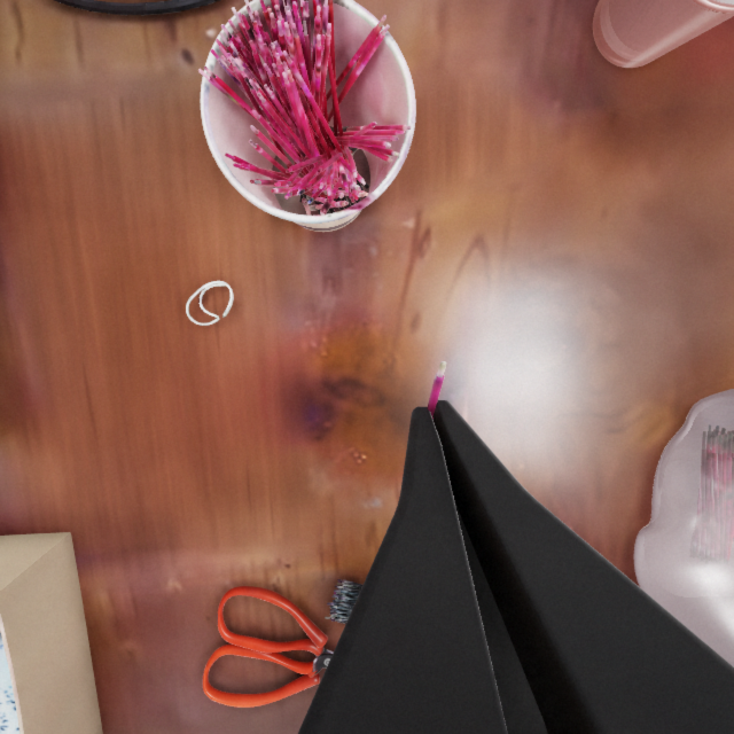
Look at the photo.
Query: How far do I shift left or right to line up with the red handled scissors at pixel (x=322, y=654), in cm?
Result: 4.3 centimetres left
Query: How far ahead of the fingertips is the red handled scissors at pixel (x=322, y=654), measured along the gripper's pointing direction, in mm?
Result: 16 millimetres
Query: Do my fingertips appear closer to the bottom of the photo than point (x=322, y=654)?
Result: no
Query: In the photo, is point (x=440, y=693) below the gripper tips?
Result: yes
